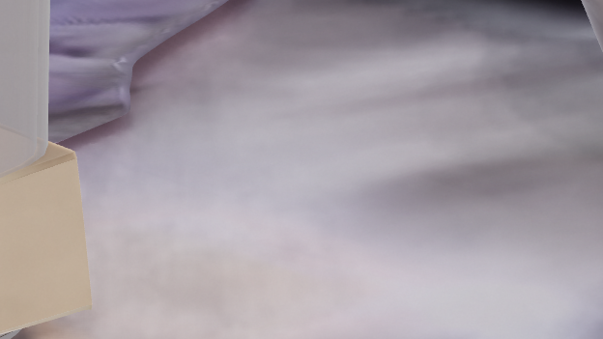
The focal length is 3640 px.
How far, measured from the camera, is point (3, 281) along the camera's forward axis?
0.956 meters

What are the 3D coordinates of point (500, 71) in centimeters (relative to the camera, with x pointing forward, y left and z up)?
(115.0, -6.3, 3.1)

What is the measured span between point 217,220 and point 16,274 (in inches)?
4.10

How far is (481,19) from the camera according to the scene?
120.0 centimetres

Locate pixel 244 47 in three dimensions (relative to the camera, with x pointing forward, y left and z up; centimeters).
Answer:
(119.2, 1.9, 4.0)

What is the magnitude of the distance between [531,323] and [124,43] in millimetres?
265

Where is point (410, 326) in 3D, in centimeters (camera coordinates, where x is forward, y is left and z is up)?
(96.5, -2.9, -4.2)

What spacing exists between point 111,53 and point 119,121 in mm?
46

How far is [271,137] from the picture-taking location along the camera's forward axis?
1.110 meters

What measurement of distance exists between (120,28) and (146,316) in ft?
0.755

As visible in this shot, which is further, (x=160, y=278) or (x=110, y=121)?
(x=110, y=121)

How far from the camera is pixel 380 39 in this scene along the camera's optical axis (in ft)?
3.902

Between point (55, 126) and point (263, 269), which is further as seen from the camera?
point (55, 126)

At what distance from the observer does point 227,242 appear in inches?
40.61

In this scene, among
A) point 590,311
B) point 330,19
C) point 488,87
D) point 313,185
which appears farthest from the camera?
point 330,19

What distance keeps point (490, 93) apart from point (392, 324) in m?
0.181

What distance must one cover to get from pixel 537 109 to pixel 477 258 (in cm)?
11.9

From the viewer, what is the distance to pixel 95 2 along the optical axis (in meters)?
1.224

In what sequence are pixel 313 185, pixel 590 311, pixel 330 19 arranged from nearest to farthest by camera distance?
1. pixel 590 311
2. pixel 313 185
3. pixel 330 19

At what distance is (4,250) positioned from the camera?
0.954 m

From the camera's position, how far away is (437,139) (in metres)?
1.097

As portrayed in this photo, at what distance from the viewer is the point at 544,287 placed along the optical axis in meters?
0.983

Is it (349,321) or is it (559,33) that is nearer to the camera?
(349,321)
